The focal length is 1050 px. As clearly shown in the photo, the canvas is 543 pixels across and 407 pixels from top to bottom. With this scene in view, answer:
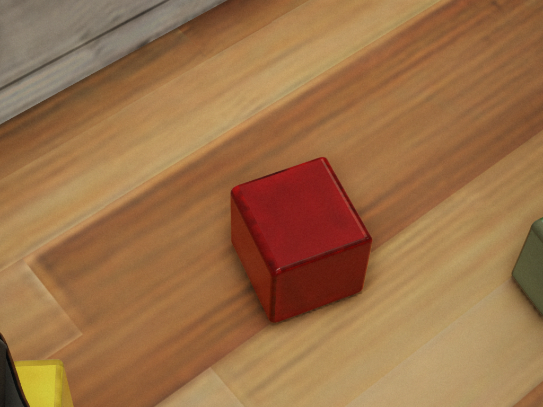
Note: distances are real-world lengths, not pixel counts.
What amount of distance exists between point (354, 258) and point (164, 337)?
57mm

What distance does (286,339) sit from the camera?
29.3 centimetres

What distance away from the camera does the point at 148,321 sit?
0.295 m

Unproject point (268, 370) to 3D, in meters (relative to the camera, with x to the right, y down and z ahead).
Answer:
(-0.001, 0.045, 0.288)

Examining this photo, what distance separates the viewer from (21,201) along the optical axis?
316mm

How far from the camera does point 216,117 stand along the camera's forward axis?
337 millimetres

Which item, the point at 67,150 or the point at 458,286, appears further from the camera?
the point at 67,150

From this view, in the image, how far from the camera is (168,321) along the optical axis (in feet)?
0.968

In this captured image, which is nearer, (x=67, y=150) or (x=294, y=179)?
(x=294, y=179)

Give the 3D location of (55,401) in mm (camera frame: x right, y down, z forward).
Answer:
(-36, 33, 175)

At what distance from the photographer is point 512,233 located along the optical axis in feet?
1.034

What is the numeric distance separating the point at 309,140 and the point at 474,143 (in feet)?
0.172

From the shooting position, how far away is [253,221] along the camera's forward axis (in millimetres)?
280

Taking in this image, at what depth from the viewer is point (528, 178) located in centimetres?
32.7

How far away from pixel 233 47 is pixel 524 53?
0.098m

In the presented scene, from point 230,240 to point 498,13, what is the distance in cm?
13.2

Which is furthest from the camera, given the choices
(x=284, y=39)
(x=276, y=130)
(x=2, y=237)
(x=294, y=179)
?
(x=284, y=39)
